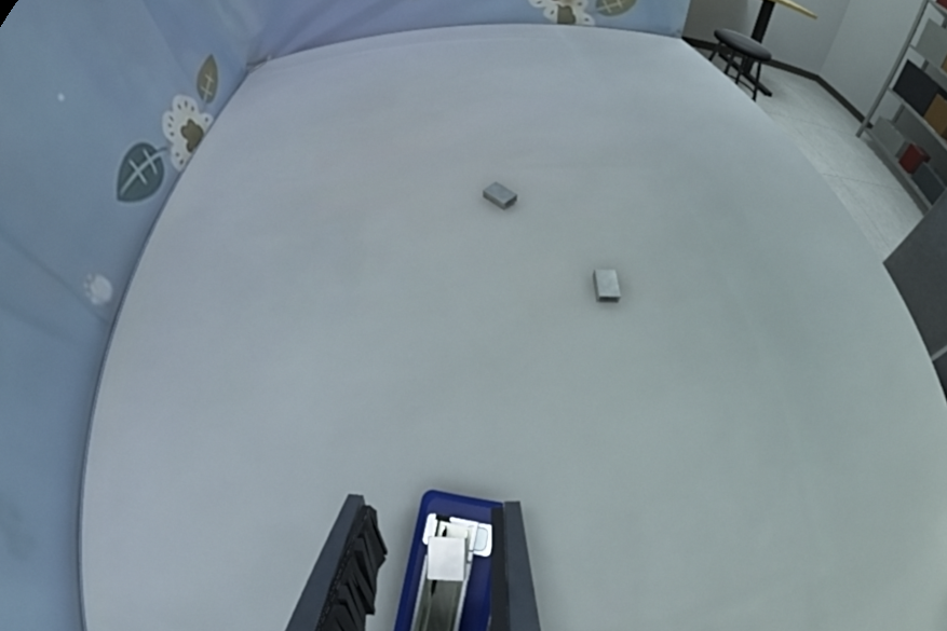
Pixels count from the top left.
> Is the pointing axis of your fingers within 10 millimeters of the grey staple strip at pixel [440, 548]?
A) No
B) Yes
A
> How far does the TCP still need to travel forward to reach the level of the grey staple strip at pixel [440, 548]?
13 millimeters
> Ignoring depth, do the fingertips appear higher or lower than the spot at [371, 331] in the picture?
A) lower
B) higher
A
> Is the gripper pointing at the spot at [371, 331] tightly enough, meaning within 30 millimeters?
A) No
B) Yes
A
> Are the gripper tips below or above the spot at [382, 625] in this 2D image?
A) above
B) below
A
